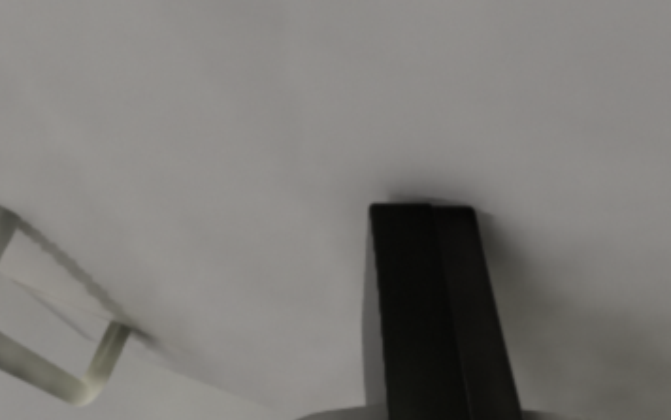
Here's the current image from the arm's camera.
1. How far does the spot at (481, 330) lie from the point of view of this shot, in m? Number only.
0.073
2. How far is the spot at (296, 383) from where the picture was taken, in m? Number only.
0.245
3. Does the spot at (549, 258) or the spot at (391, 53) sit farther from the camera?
spot at (549, 258)
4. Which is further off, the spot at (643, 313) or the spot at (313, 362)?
spot at (313, 362)
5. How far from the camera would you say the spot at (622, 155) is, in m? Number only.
0.068
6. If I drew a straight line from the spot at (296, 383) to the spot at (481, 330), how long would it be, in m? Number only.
0.179
